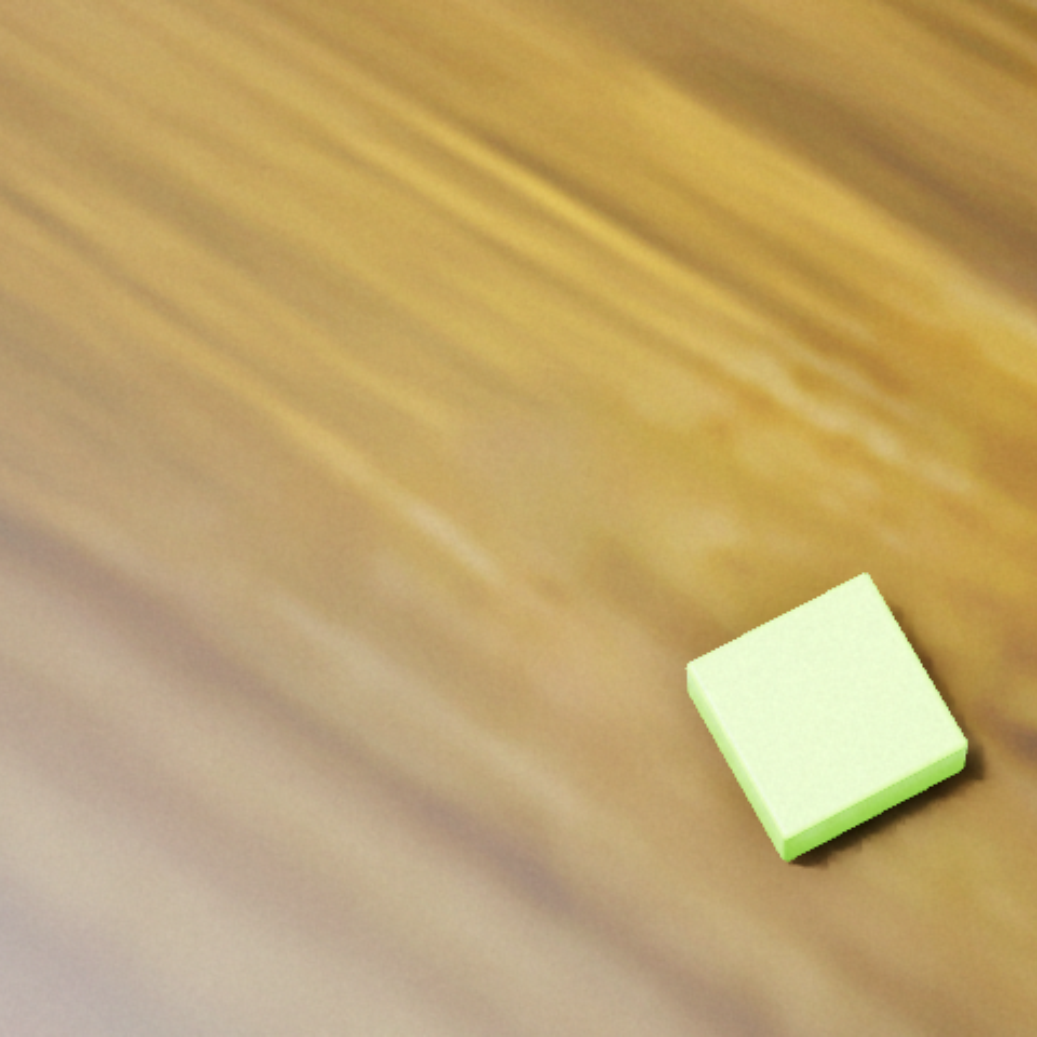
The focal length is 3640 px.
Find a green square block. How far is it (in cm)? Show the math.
Pixel: (830, 746)
Endpoints: (775, 620), (879, 812)
Span in the image = sqrt((879 - 775)**2 + (812 - 620)**2) = 218 px
True span ~ 2.8 cm
Distance from the camera = focal length * true span / span in the image = 3640 * 2.8 / 218 = 46.8 cm
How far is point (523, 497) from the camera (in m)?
0.49
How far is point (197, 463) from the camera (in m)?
0.50
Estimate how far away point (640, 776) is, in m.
0.48
